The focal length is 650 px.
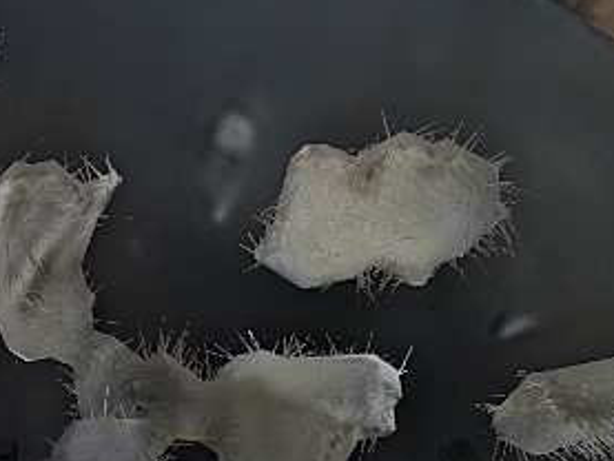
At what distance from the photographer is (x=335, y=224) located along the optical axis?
4.72 inches

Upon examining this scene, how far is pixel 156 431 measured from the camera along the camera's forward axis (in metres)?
0.127

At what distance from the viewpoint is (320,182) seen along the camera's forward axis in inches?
4.72

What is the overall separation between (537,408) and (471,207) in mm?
43

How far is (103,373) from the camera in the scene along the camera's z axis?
0.406 ft

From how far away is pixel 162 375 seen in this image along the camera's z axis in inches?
4.99

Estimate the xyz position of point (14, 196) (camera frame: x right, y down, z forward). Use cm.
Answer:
(-5.3, -0.6, 11.0)

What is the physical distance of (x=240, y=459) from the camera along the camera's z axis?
0.130 metres

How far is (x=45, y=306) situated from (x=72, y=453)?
0.094ft

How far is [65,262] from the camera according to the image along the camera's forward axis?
11.8 cm

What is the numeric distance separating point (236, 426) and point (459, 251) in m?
0.054

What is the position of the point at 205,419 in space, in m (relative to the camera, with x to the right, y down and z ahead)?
(-0.020, 0.035, 0.128)

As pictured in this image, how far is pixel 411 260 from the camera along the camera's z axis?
12.5 cm

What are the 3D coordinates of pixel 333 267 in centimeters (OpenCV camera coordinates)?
(0.4, 0.6, 12.3)

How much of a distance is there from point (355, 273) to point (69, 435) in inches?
2.42

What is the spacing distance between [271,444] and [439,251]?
49mm

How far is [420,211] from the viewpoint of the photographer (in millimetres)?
118
